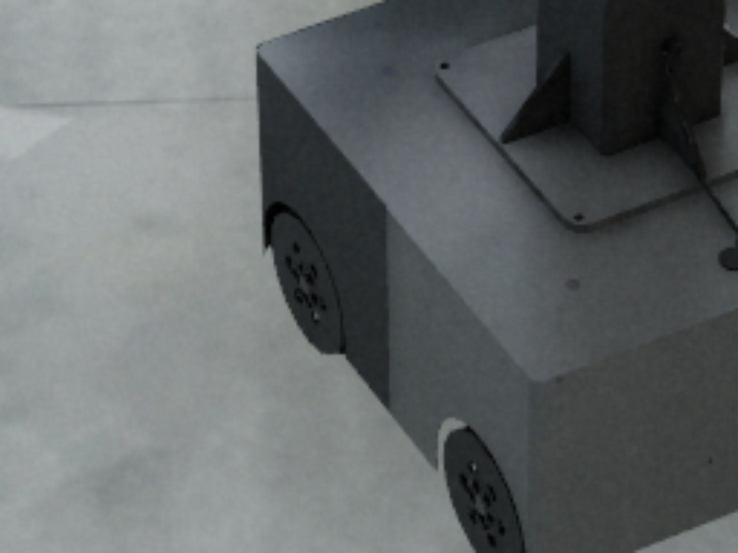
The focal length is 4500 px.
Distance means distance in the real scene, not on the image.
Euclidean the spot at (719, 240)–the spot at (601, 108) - 0.5 ft
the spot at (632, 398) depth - 12.2 ft
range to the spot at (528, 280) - 12.3 ft
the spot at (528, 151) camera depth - 12.7 ft
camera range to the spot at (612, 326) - 12.2 ft
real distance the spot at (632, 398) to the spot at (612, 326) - 0.2 ft
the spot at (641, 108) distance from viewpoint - 12.6 ft
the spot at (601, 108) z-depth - 12.5 ft
